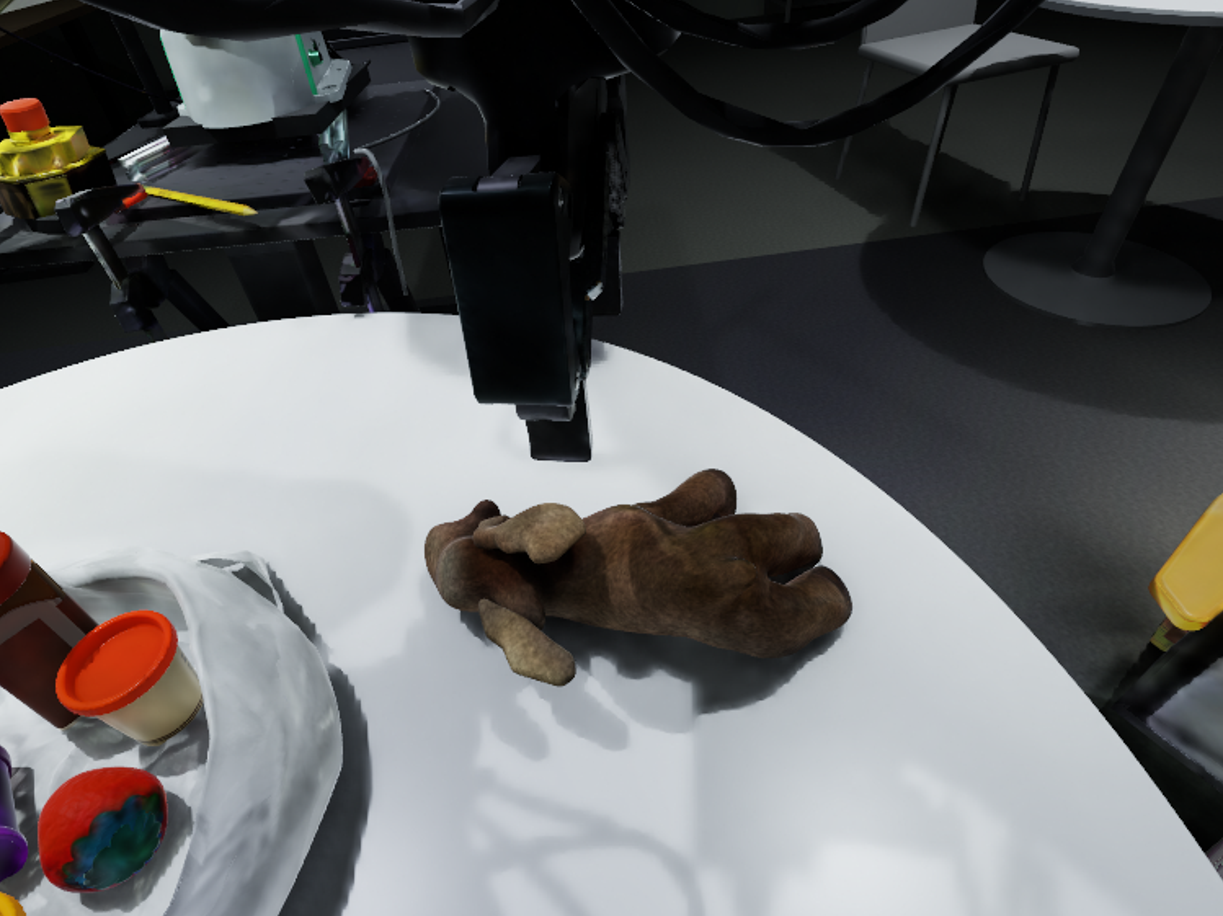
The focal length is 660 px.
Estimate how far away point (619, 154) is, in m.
0.215
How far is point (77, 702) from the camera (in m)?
0.292
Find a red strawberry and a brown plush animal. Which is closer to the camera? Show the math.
Red strawberry: at (102, 835), depth: about 26.7 cm
Brown plush animal: at (621, 570), depth: about 31.1 cm
Depths: 26.7 < 31.1
Answer: red strawberry
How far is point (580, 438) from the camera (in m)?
0.216
